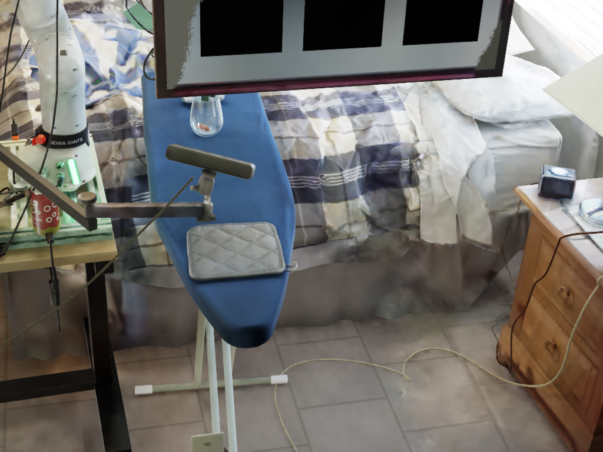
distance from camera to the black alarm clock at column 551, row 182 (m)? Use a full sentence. From the look of it, the black alarm clock at column 551, row 182 is 3.02 m from the camera.
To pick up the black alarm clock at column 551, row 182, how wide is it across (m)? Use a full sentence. To grasp the black alarm clock at column 551, row 182, the gripper must open about 0.12 m.
